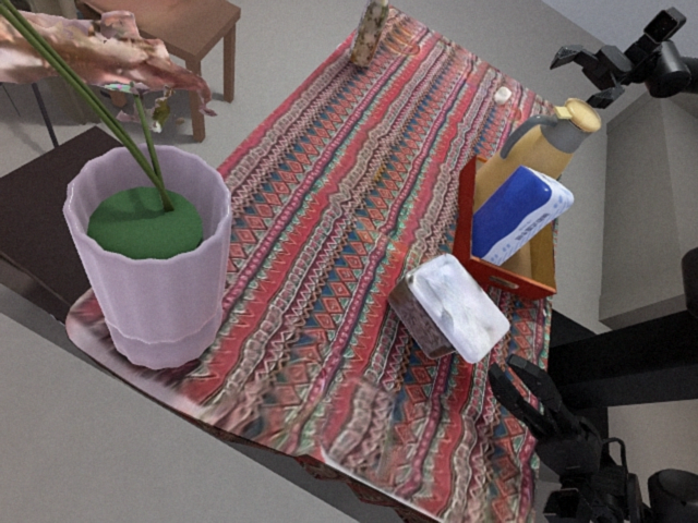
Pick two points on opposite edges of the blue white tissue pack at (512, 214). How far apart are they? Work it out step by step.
Actual size: about 12.0 cm
Edges: (491, 193), (533, 235)
Apparent size = sqrt((533 - 491)^2 + (235 - 193)^2) = 59 px
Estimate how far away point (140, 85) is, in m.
0.351
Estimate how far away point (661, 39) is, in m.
0.731
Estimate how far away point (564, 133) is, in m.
0.645
